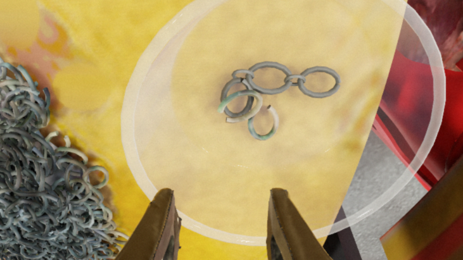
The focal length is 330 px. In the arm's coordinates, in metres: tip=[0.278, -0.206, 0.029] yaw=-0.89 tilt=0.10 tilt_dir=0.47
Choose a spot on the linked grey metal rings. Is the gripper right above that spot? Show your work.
Linked grey metal rings: pixel (277, 90)
Where the gripper would land: (218, 111)
Offset right in the picture ≈ 0.024 m
Offset up in the picture ≈ 0.015 m
Picture right, in the arm's axes = (cos(yaw), sin(yaw)) = (cos(-0.89), sin(-0.89)) = (0.629, -0.777)
Picture up, in the arm's axes = (-sin(yaw), cos(yaw)) = (0.777, 0.629)
Move = offset right · picture right + offset up · picture up = 0.024 · (0.629, -0.777) + 0.015 · (0.777, 0.629) = (0.027, -0.009) m
New position = tip + move = (0.278, -0.206) + (0.027, -0.009) = (0.305, -0.215) m
Length of the move = √(0.027² + (-0.009)²) = 0.028 m
Lined up (within 0.02 m)? 0.028 ≥ 0.02, so no
